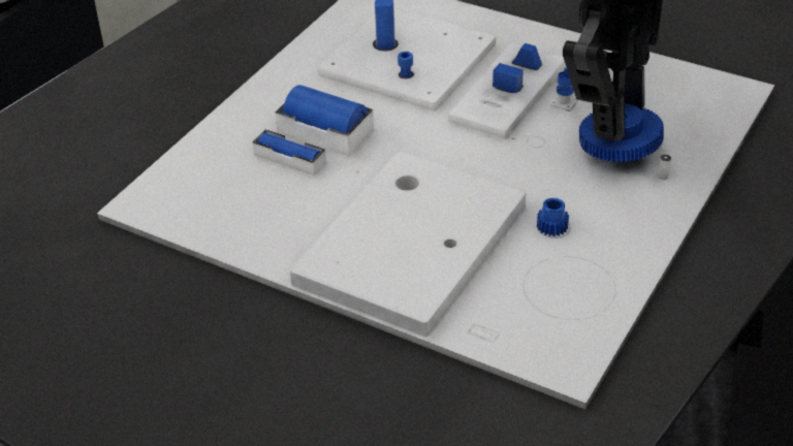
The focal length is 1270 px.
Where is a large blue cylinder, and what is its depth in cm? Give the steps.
Location: (315, 105)
Edge pixels: (286, 98), (357, 121)
Size in the image = √((357 − 286)² + (121 − 98)²) = 75 px
Real size ≈ 5.9 cm
Depth = focal length × real size ÷ size in the image = 1270 × 5.9 ÷ 75 = 99.9 cm
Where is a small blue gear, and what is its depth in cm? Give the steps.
Location: (553, 224)
Edge pixels: (552, 198), (552, 235)
Size in the image = 235 − 198 = 37 px
Real size ≈ 2.6 cm
Depth = focal length × real size ÷ size in the image = 1270 × 2.6 ÷ 37 = 89.2 cm
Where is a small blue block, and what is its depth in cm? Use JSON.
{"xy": [529, 60], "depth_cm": 103.4}
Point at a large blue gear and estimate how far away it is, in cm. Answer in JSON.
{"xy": [641, 122], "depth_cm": 93.3}
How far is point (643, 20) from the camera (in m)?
0.894
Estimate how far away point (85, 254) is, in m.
0.901
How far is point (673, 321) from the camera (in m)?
0.836
